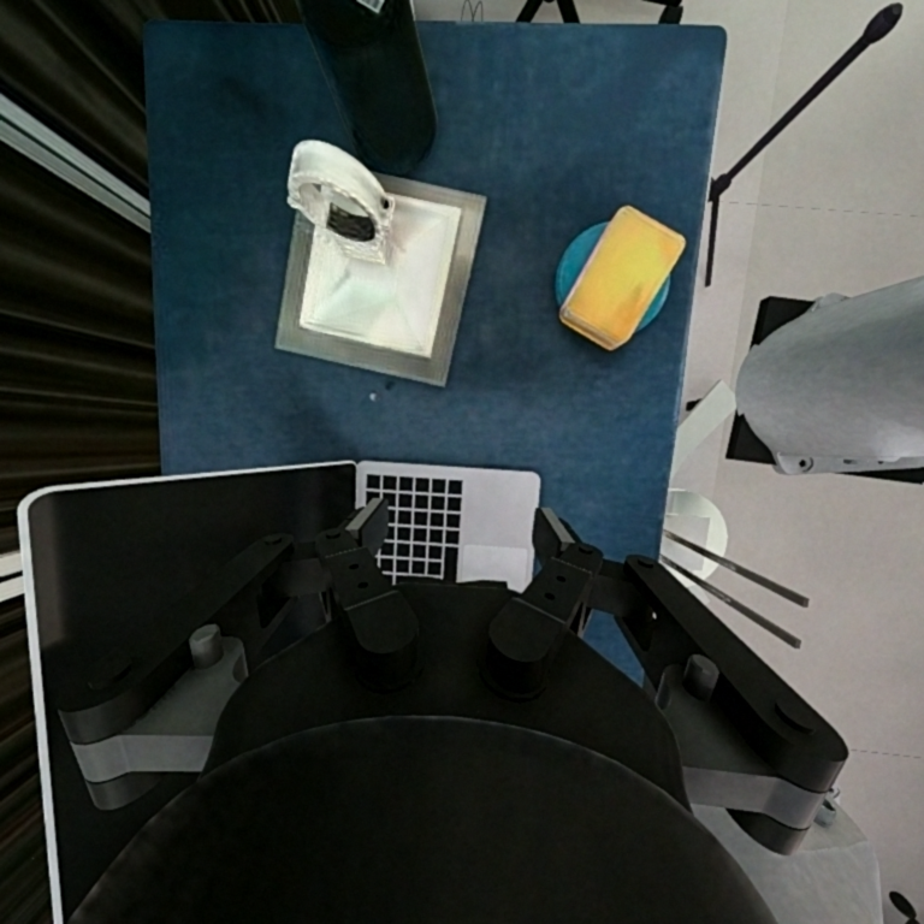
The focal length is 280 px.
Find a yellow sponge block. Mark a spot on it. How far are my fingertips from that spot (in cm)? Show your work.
Where the fingertips would meet: pixel (460, 518), depth: about 15.3 cm
Yellow sponge block: pixel (628, 277), depth: about 26.2 cm
Forward = object depth - fingertip depth = 26.2 - 15.3 = 10.9 cm
Right of the fingertips: about 15.7 cm
Down from the fingertips: about -20.3 cm
Straight-line distance = sqrt(forward^2 + right^2 + down^2) = sqrt(10.9^2 + 15.7^2 + (-20.3)^2) = 27.9 cm
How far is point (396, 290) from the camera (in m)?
0.280
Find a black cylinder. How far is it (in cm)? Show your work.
Pixel: (389, 58)
Edges: (330, 93), (424, 62)
Apparent size = sqrt((424 - 330)^2 + (93 - 62)^2) = 99 px
Physical size: about 8.5 cm
Distance from the camera = focal length * physical size / apparent size = 280 * 8.5 / 99 = 24.0 cm
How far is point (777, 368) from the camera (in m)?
0.269
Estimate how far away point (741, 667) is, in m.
0.060
